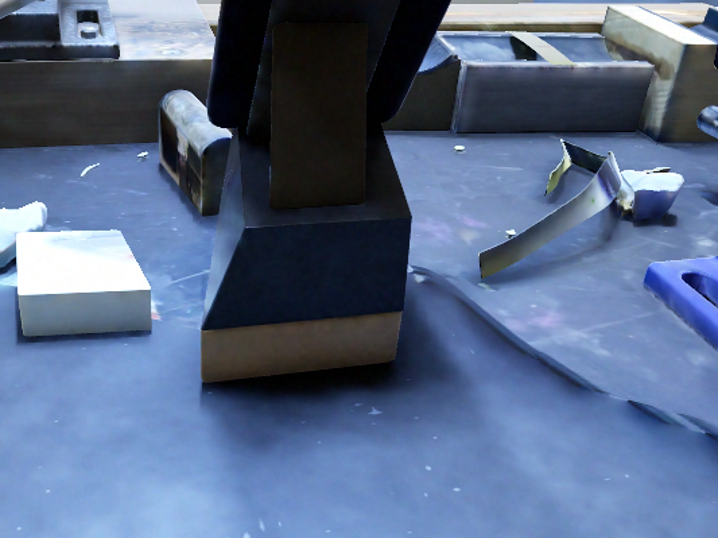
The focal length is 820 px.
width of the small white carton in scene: 1.7 inches.
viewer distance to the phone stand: 9.4 inches.
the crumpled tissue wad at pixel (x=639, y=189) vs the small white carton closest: The small white carton.
